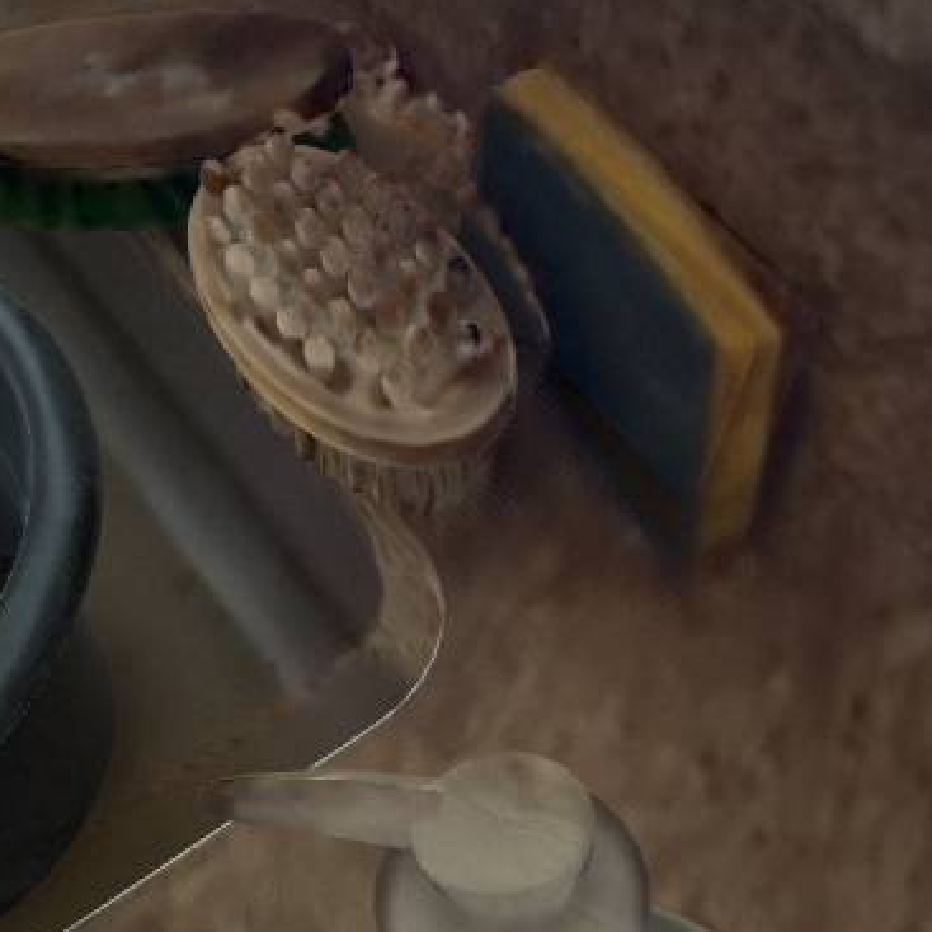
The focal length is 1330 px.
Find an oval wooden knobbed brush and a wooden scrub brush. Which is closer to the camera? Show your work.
Oval wooden knobbed brush: at (402, 369), depth ≈ 30.5 cm
Wooden scrub brush: at (16, 97), depth ≈ 37.6 cm
Compare the depths: 30.5 < 37.6
Answer: oval wooden knobbed brush
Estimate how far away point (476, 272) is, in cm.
34.6
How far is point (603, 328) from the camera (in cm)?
34.5
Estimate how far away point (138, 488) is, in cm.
48.6
